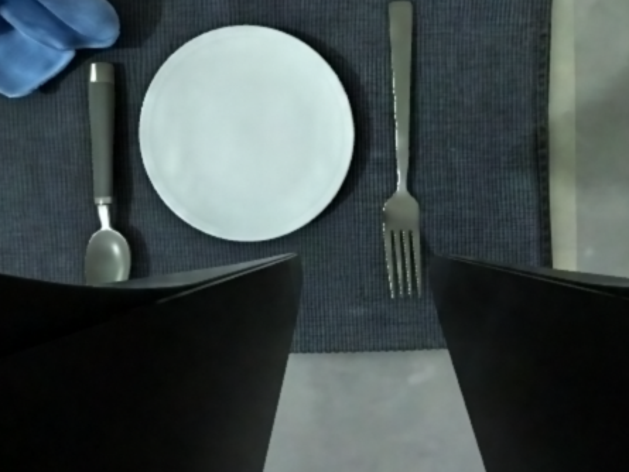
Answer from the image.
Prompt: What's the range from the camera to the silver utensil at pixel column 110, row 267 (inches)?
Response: 9in

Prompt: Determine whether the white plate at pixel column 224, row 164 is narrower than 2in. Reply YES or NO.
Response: NO

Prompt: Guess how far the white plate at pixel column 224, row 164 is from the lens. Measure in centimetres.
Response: 22cm

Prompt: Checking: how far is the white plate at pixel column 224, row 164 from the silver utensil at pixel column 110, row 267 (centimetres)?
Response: 11cm

